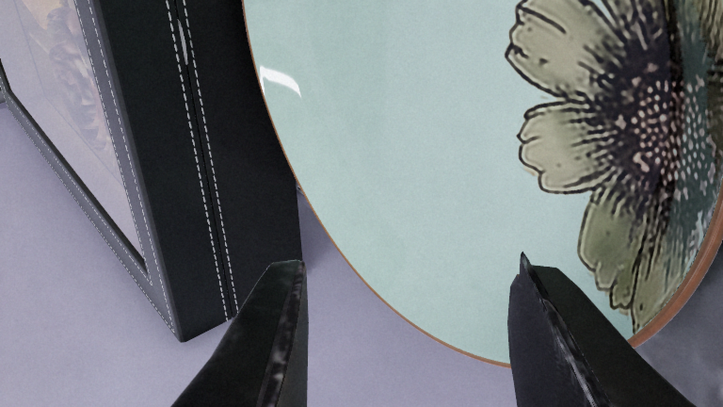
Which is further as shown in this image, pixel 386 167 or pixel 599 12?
pixel 386 167

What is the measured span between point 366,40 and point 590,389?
0.188 meters

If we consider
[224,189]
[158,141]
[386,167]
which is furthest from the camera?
[224,189]

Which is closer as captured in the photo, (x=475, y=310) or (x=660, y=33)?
(x=660, y=33)

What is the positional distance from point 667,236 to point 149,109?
8.01 inches

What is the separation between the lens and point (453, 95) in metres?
0.209

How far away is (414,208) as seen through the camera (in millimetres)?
248

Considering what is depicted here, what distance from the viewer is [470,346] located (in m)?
0.227

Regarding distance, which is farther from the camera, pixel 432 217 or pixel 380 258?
pixel 380 258

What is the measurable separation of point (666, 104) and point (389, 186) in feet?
0.406

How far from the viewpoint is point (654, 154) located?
0.155m

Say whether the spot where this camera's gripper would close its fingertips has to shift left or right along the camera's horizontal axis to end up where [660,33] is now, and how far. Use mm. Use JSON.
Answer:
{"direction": "right", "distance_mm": 57}

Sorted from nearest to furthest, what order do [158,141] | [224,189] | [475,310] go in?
1. [475,310]
2. [158,141]
3. [224,189]

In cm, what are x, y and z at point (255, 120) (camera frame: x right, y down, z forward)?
(-4.9, -3.9, 30.8)

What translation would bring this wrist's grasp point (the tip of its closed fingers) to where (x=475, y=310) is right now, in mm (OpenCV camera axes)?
(32, 15, 132)

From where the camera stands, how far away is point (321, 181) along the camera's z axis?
279mm

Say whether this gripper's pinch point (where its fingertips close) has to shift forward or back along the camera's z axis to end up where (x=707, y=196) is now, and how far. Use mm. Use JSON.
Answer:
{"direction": "forward", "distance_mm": 39}

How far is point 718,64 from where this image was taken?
0.125 m

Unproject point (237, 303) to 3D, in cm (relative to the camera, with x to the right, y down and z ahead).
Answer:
(-6.7, 5.4, 35.6)

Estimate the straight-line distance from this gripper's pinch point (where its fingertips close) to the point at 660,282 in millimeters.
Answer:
86

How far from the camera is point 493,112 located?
19.7cm

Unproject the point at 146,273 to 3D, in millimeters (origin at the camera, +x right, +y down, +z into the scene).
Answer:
(-113, 37, 349)

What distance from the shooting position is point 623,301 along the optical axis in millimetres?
171

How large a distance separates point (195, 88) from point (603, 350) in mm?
241

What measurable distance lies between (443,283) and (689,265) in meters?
0.108

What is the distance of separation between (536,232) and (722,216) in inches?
2.82

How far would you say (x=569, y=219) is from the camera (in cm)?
18.8
